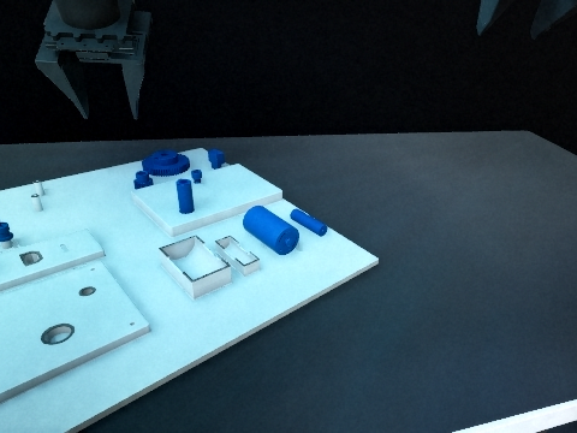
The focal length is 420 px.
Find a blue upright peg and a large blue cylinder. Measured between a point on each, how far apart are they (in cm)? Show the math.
Blue upright peg: at (189, 208), depth ≈ 47.8 cm
Large blue cylinder: at (274, 226), depth ≈ 43.8 cm
Offset in the image plane ≈ 10.5 cm
Depth offset = 47.8 − 43.8 = 4.0 cm
Total distance = √(offset in the image plane² + depth offset²) = √(10.5² + 4.0²) = 11.2 cm
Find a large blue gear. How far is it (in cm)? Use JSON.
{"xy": [173, 160], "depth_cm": 59.5}
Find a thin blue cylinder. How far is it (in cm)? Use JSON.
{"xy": [298, 217], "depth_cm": 49.8}
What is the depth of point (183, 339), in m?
0.340
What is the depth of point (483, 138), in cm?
86.0
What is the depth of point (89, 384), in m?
0.298
